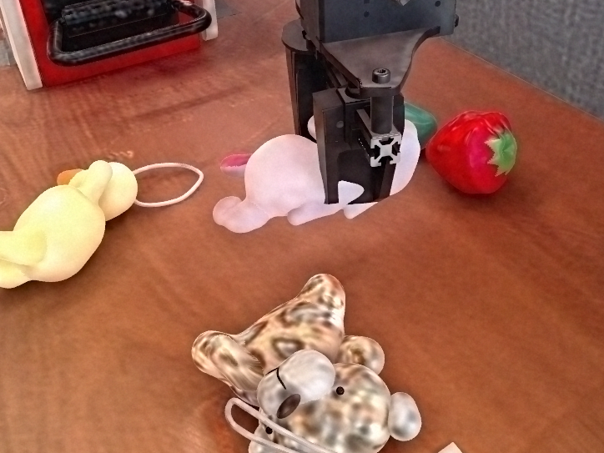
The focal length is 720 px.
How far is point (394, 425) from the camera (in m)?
0.221
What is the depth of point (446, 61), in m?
0.458
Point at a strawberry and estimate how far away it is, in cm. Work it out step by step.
Location: (463, 159)
Opposite edges: (447, 180), (508, 120)
Size in the image = √((508 - 447)² + (180 - 120)²) = 86 px
True size ≈ 4.0 cm
Depth = focal length · true size / size in the image = 720 · 4.0 / 86 = 33.5 cm
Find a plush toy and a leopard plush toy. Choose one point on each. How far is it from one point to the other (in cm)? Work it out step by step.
Plush toy: pixel (291, 167), depth ≈ 26.4 cm
Leopard plush toy: pixel (311, 368), depth ≈ 22.3 cm
Difference in the image plane ≈ 6.2 cm
Depth difference = 26.4 - 22.3 = 4.1 cm
Straight-line distance = √(difference in the image plane² + depth difference²) = √(6.2² + 4.1²) = 7.4 cm
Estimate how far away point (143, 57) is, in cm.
49.0
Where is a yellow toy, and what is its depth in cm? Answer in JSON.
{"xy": [83, 205], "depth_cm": 31.0}
